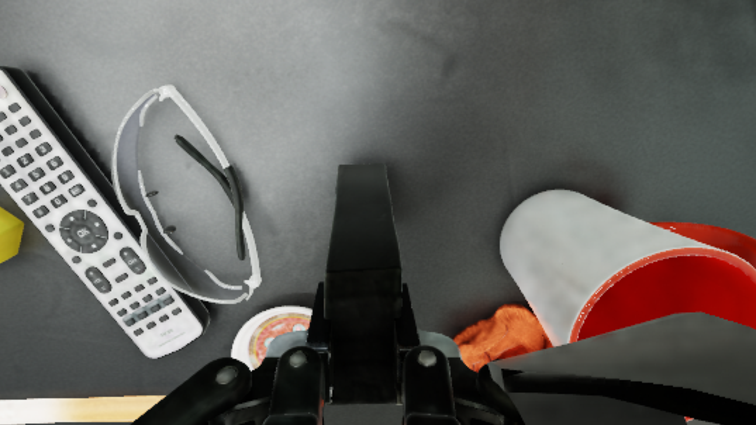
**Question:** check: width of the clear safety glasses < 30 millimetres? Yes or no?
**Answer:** No.

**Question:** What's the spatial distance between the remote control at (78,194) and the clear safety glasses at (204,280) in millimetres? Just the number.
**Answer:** 94

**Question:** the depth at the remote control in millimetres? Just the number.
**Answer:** 241

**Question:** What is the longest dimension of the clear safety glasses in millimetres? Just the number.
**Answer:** 141

